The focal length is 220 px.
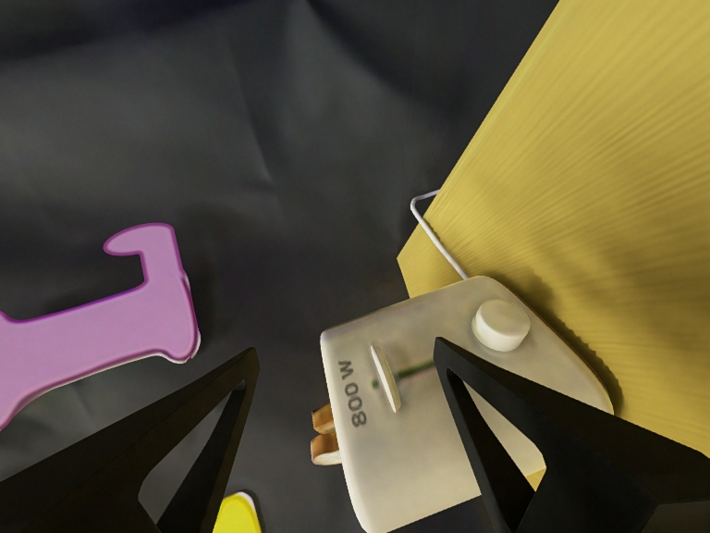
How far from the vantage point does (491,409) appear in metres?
0.123

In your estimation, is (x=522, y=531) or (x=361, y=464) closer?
(x=522, y=531)

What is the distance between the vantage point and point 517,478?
7.6cm

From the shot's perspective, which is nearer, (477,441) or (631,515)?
(631,515)

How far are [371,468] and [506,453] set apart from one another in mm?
69

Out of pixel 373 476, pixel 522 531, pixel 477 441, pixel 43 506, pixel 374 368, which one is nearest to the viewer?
pixel 43 506

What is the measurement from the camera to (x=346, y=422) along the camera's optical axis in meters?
0.129

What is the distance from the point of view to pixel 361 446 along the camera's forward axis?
12.1 centimetres

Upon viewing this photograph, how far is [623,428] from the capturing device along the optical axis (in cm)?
4.7

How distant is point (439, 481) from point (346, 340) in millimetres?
91

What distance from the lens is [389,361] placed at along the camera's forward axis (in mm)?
149

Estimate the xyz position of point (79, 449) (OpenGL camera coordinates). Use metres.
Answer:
(-0.060, -0.040, -0.048)

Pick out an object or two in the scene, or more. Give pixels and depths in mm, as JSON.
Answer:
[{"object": "white toaster cord", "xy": [434, 239], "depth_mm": 277}]

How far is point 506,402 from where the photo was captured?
65 mm

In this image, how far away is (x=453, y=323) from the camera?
0.525 ft

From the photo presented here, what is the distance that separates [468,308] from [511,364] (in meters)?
0.043

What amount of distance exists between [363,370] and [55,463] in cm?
12.6

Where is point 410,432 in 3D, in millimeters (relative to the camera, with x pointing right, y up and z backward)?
(31, -91, -122)
